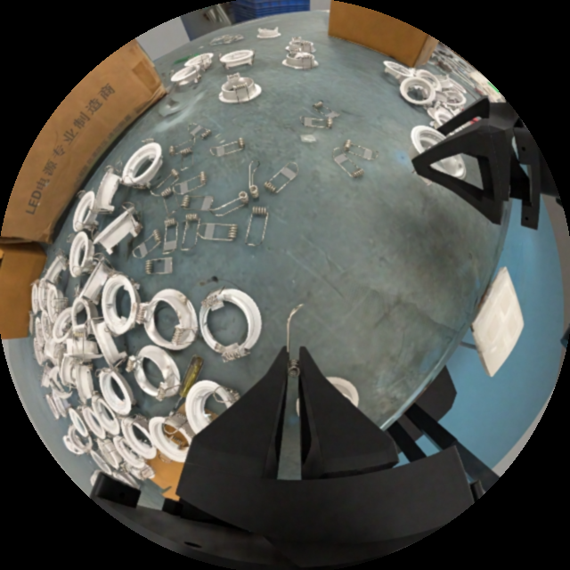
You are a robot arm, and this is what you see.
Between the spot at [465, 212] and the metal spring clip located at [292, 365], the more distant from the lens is the spot at [465, 212].
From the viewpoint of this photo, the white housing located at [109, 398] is 0.151 m away.
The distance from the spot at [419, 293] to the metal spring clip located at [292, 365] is 0.153 m.
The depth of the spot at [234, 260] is 0.178 m.
